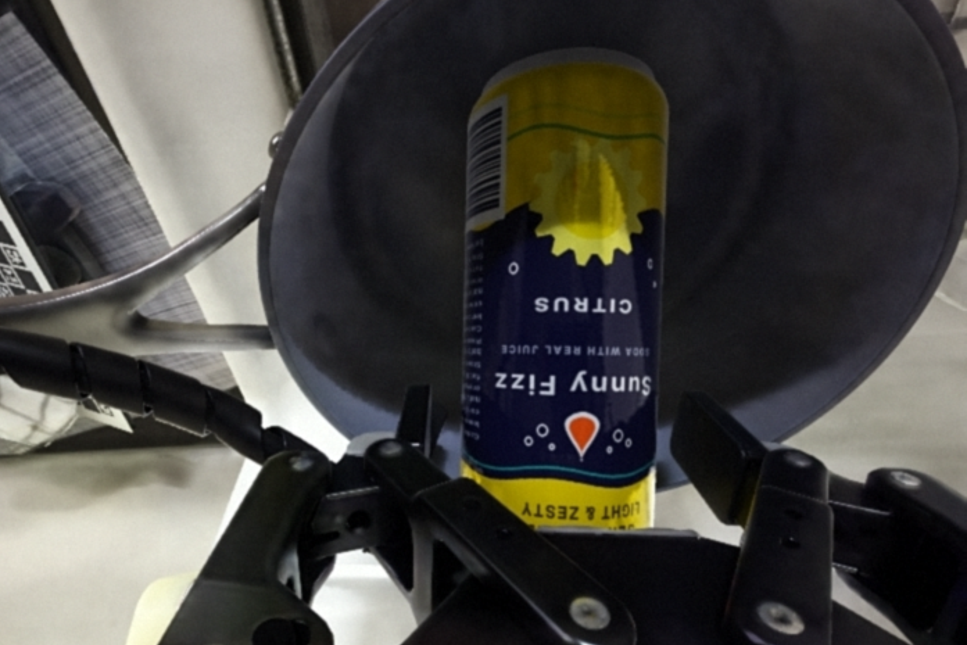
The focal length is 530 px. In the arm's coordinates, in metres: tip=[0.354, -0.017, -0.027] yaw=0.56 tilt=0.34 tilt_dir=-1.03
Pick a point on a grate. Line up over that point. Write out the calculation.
Grate: pixel (268, 3)
Going straight down, the gripper lands at: (537, 352)
Gap right in the picture ≈ -0.101 m
Gap up in the picture ≈ 0.089 m
Picture right, in the arm's axes = (cos(yaw), sin(yaw)) = (cos(0.56), sin(0.56)) = (0.847, 0.531)
Picture up, in the arm's axes = (-sin(yaw), cos(yaw)) = (-0.531, 0.847)
Move = gap right × picture right + gap up × picture up = -0.101 × (0.847, 0.531) + 0.089 × (-0.531, 0.847) = (-0.133, 0.022) m
Goal = tip + move = (0.354, -0.017) + (-0.133, 0.022) = (0.221, 0.005) m
Length of the move = √((-0.133)² + 0.022²) = 0.135 m
Lined up before moving (within 0.02 m)? 0.135 ≥ 0.02, so no
